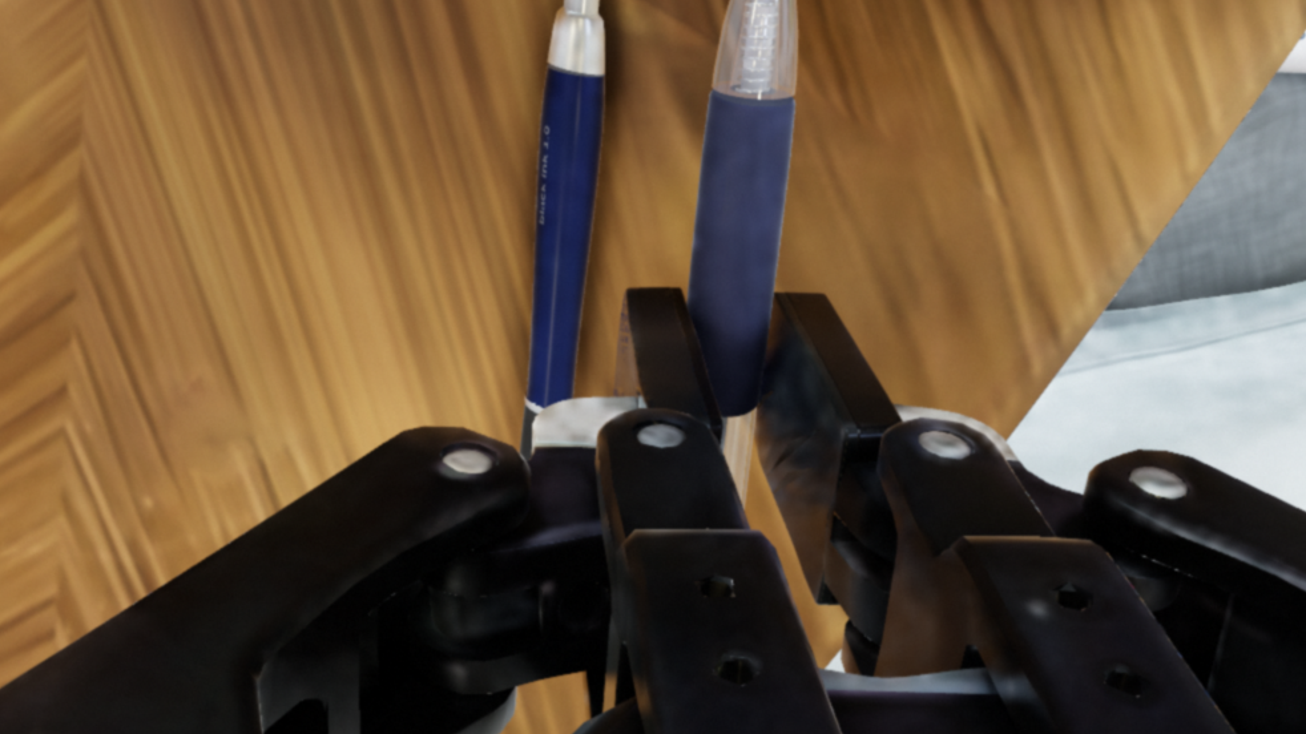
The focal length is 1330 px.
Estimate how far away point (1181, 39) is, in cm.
23.1
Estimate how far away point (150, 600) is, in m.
0.096
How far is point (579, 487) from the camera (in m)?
0.126
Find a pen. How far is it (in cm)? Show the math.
Location: (728, 297)
Opposite edges: (695, 217), (781, 227)
Size in the image = √((781 - 695)² + (227 - 217)²) = 87 px
Actual size ≈ 1.0 cm
Depth = focal length · actual size / size in the image = 1330 · 1.0 / 87 = 15.3 cm
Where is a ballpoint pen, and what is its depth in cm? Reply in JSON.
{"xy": [571, 145], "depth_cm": 24.4}
